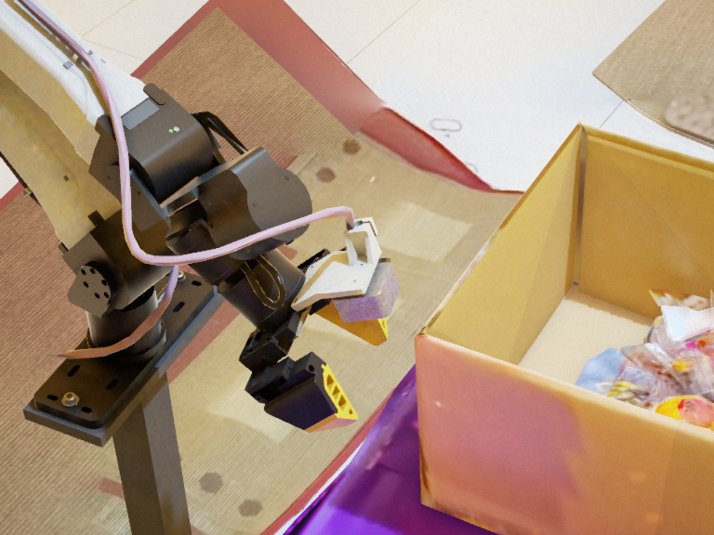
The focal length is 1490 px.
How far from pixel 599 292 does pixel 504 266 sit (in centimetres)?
20.3

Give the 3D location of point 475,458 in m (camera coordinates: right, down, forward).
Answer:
(0.090, 0.146, 1.132)

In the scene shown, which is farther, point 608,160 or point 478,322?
point 608,160

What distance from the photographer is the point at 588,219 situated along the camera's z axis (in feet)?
4.342

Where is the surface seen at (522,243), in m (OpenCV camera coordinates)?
(0.136, -0.019, 1.221)

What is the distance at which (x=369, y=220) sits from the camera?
3.735ft

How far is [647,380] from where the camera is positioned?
1.245 metres

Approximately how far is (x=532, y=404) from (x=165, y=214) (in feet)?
1.011

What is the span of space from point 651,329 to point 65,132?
53.7cm

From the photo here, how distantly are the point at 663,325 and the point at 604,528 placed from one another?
0.860 ft

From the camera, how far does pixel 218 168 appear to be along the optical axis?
1.132m

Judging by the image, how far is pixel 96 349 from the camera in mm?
1281

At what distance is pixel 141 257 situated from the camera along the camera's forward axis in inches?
40.49

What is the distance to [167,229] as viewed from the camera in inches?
48.88

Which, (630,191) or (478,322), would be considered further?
(630,191)

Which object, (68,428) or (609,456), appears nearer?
(609,456)

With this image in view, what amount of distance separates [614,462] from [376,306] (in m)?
0.209

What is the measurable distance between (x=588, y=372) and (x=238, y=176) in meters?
0.388

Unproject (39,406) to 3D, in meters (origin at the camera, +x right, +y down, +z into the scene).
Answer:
(-0.271, 0.119, 1.270)

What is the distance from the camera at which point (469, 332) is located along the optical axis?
116.9cm

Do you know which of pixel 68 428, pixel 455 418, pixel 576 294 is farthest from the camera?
pixel 576 294

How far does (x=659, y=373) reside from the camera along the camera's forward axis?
1.251 metres

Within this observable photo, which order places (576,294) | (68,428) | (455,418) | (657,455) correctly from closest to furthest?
(657,455) → (455,418) → (68,428) → (576,294)
